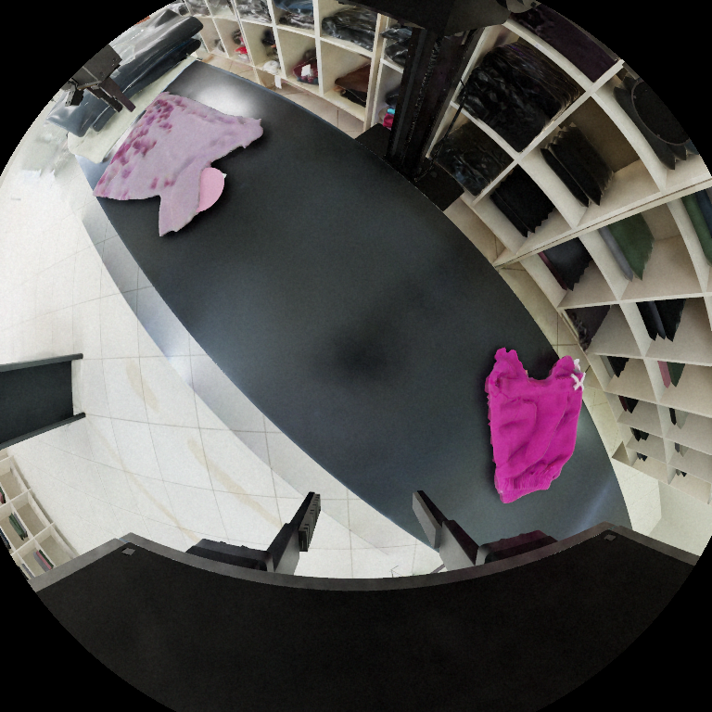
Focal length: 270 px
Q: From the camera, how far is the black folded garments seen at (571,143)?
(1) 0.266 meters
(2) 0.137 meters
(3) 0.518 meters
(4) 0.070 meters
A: (3) 0.518 meters
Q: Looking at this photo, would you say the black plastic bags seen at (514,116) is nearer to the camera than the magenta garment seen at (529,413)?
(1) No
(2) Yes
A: (1) No
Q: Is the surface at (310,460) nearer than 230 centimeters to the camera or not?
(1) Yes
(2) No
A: (1) Yes
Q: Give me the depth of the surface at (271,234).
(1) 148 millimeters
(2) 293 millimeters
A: (2) 293 millimeters
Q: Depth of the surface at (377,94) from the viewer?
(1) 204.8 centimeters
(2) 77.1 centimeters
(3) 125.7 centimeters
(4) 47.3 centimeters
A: (2) 77.1 centimeters
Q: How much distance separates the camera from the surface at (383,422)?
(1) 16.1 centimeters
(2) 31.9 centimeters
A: (2) 31.9 centimeters
